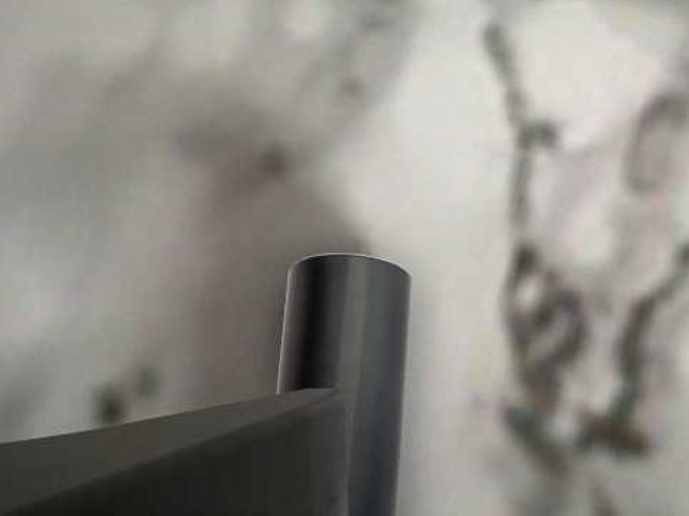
(1) Is the gripper more to the left than the spot at (380, 435) is?
(A) No
(B) Yes
Solution: A
(2) Is the gripper more to the left than the spot at (395, 393) is?
(A) No
(B) Yes
Solution: A
(3) Is the gripper more to the left than the spot at (366, 436) is?
(A) No
(B) Yes
Solution: A
(4) What's the range from the camera to the spot at (380, 435)?
(A) 52 millimeters
(B) 133 millimeters
(C) 83 millimeters
(D) 213 millimeters
Solution: B
(5) What distance along the pointing axis separates the jaws from the spot at (395, 393)?
(A) 98 millimeters
(B) 49 millimeters
Solution: B
